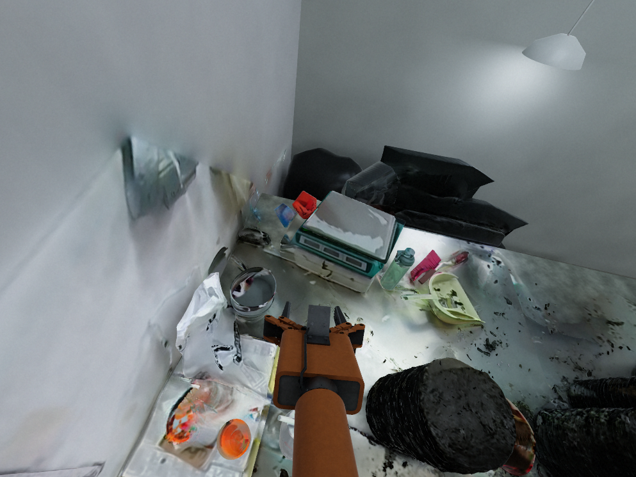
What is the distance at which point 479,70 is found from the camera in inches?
57.18

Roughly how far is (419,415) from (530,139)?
5.979ft

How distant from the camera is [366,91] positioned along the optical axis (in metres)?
1.61

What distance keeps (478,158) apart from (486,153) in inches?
1.85

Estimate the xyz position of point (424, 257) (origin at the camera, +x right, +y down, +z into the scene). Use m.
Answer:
(0.488, 0.096, 1.231)

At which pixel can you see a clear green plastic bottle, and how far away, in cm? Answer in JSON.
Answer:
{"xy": [398, 273], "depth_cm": 102.1}

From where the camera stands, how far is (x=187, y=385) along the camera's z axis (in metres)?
0.78

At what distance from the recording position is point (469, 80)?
1493 millimetres

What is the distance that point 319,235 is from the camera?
1013mm

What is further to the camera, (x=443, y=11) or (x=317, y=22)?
(x=317, y=22)

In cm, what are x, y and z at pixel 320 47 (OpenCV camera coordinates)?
(0.5, -105.8, 147.8)

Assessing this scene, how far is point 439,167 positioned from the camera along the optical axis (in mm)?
1212

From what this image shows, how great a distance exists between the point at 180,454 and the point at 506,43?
213.0 cm

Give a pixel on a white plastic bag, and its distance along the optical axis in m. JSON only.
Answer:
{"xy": [215, 348], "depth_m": 0.812}

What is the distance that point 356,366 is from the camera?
259 millimetres

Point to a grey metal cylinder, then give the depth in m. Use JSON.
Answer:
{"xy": [250, 303], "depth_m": 0.893}

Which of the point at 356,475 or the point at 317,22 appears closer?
the point at 356,475

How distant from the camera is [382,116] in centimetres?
170.1

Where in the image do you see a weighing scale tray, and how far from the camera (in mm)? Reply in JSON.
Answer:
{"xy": [334, 221], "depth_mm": 1009}

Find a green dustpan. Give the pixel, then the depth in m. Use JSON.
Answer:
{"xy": [442, 303], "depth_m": 1.119}

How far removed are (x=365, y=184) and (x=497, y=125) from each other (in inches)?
44.22

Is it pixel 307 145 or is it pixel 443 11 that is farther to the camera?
pixel 307 145
